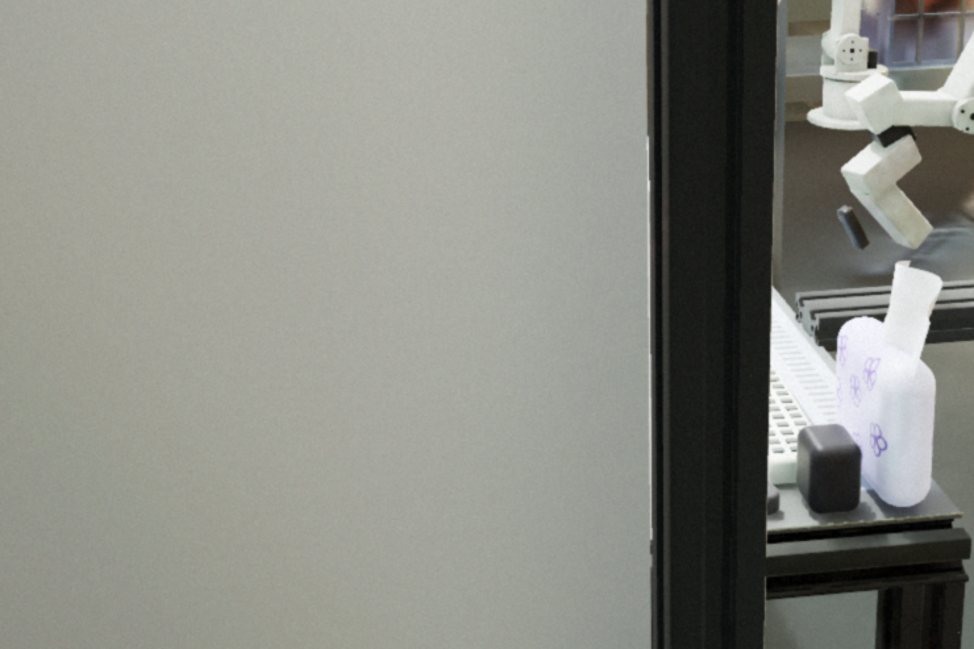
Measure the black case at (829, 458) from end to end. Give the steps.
Actual size ≈ 5.5 cm
Edges: (829, 423), (829, 514)
Apparent size = 514 - 423 = 91 px
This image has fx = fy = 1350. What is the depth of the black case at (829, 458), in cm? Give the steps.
Depth = focal length · actual size / apparent size = 1350 · 5.5 / 91 = 81.6 cm
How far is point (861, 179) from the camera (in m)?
1.034
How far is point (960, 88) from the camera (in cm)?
104.0
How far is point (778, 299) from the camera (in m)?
1.168
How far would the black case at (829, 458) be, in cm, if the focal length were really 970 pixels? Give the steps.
Depth = focal length · actual size / apparent size = 970 · 5.5 / 91 = 58.6 cm
